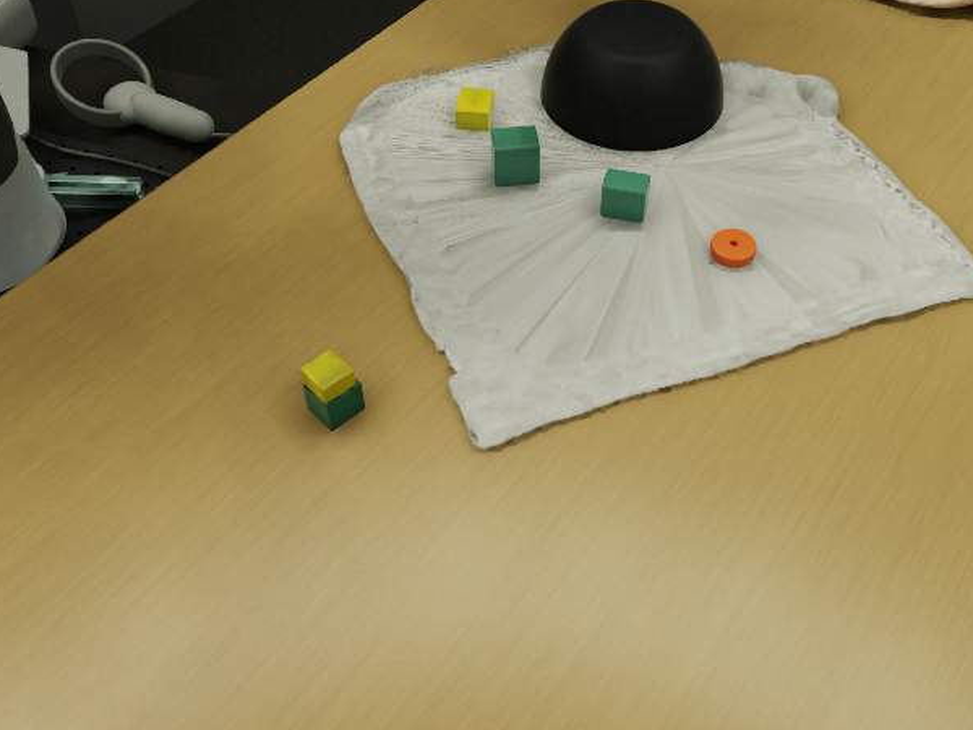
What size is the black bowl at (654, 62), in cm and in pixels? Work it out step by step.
Real span: about 15.7 cm
Opposite edges: (546, 64), (722, 86)
Span in the image = sqrt((722 - 546)^2 + (86 - 64)^2) = 177 px
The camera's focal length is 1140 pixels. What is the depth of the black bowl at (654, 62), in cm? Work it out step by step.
Depth = focal length * real span / span in the image = 1140 * 15.7 / 177 = 101.1 cm
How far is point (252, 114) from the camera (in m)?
1.171
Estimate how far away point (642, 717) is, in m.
0.635
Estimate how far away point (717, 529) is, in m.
0.722
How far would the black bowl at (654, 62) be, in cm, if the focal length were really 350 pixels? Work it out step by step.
Depth = focal length * real span / span in the image = 350 * 15.7 / 177 = 31.0 cm
